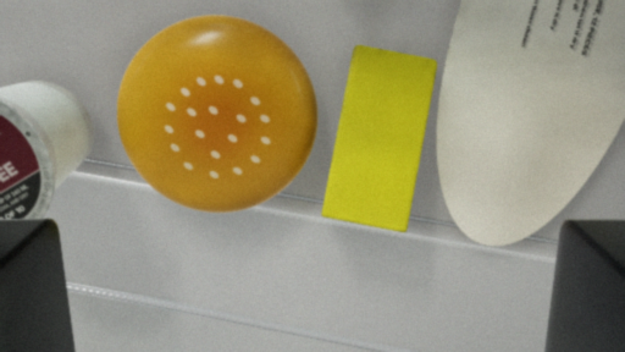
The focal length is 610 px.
how far is the spot at x=223, y=26 off the gripper line vertically in the hand cam up 2.5 cm
Sideways distance, fingertips to the spot at x=368, y=155? right 2.0 cm
Distance between end-effector fingertips and the toy burger bun? 13.5 cm
